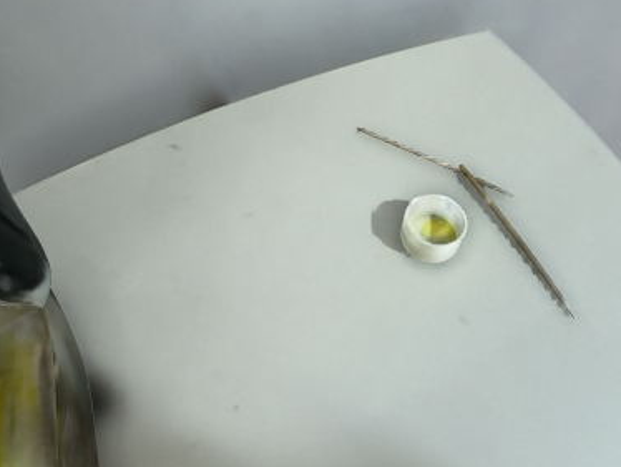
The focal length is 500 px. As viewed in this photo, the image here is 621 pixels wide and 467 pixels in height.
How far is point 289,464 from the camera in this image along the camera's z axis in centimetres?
19.3

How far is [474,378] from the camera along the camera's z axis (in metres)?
0.21

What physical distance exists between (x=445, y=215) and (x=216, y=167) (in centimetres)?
12.9

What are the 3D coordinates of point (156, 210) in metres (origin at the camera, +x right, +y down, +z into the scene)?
(-0.083, -0.013, 0.263)

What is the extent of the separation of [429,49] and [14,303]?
1.002ft

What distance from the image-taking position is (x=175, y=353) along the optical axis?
0.722ft

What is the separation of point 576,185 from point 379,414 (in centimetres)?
18.1

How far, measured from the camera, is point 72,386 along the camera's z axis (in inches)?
7.47

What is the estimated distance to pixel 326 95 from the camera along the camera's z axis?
0.31 metres

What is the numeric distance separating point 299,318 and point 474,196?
11.8 cm

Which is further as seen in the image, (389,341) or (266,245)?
(266,245)

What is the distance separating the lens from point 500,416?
0.20 m

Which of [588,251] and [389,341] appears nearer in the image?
[389,341]

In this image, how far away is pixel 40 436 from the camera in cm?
17.7

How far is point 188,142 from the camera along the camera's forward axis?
29.0cm

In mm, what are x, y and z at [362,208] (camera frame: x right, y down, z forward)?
(27, -13, 261)

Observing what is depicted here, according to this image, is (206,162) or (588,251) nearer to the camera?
(588,251)

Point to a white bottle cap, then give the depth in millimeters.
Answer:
[430, 226], 253 millimeters
